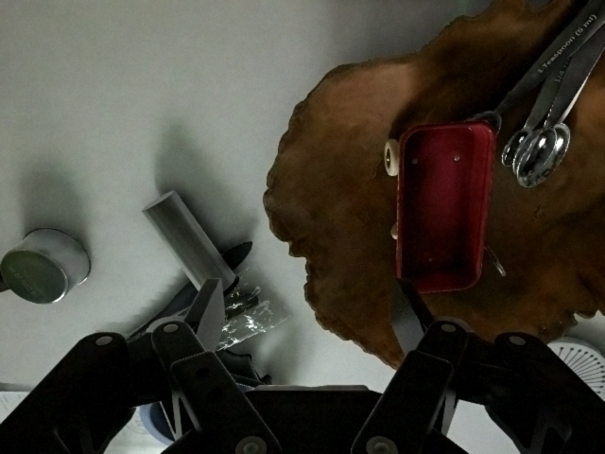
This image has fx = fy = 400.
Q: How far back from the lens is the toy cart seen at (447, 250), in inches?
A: Approximately 9.8in.
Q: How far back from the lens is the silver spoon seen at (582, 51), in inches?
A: Approximately 7.9in.
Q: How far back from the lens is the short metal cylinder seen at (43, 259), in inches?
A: Approximately 11.2in.
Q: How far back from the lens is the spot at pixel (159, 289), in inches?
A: Approximately 13.0in.
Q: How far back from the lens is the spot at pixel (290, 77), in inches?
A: Approximately 9.8in.
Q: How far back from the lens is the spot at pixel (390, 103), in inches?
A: Approximately 8.9in.
